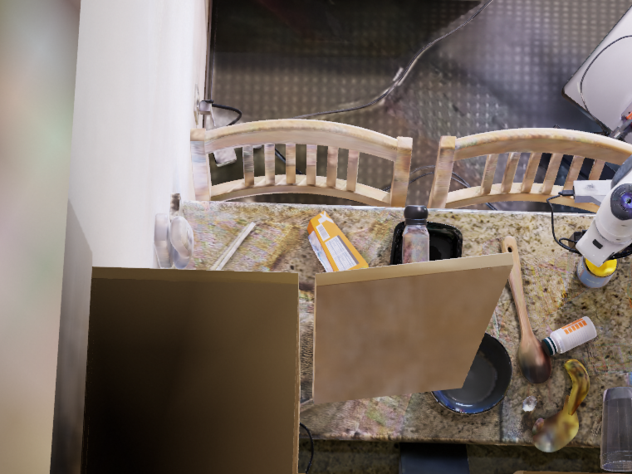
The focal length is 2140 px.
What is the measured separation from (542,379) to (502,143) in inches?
19.97

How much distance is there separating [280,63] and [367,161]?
35.2 centimetres

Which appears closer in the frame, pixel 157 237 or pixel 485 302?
pixel 485 302

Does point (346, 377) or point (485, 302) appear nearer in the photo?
point (485, 302)

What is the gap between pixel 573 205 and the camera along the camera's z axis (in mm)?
4851

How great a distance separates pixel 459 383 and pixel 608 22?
1.985m

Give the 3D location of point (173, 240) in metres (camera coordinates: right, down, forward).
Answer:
(-0.271, 0.006, 4.052)

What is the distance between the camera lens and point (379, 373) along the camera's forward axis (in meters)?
3.734

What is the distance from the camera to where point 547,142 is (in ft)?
14.873

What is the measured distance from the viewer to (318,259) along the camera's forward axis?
453.4 centimetres

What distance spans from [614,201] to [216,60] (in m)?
1.850

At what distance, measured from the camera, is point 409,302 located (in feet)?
10.397

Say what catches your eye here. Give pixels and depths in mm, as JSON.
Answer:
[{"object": "wooden chair", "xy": [334, 130], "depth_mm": 4519}, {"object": "orange carton", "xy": [328, 252], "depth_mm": 4489}]

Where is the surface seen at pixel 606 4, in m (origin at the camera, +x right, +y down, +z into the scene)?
(0.772, -0.617, 5.673)

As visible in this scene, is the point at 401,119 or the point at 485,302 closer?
the point at 485,302

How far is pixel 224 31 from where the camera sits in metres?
5.650

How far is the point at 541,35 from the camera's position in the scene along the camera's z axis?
222.54 inches

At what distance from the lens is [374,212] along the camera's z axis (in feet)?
14.959
